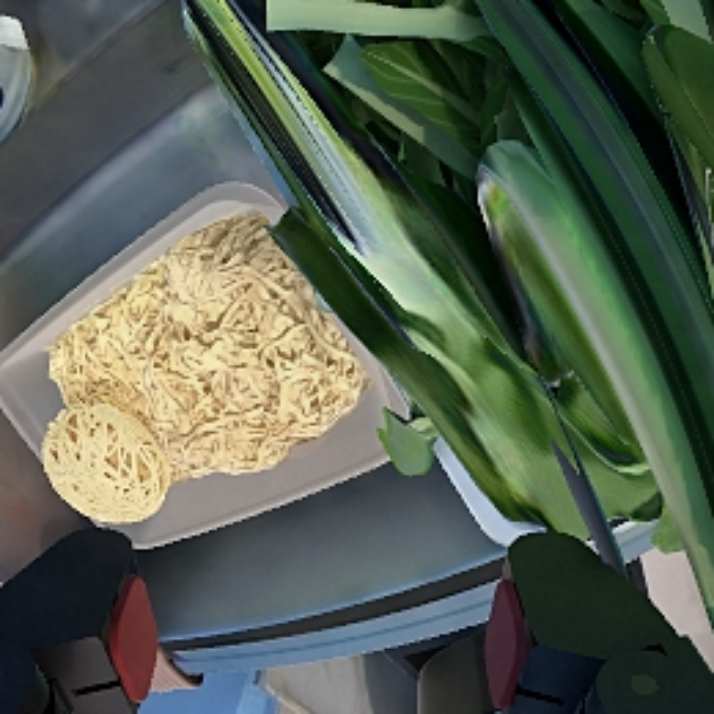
Query: Which has the larger distance to the camera, the green leafy vegetables at x=622, y=59 or the point at x=611, y=495?
Result: The point at x=611, y=495
Query: I need to know if the point at x=693, y=361 is closer than 20 cm to the camera.
Result: Yes
Query: dist the green leafy vegetables at x=622, y=59 to the point at x=627, y=402?
Result: 7.9 cm
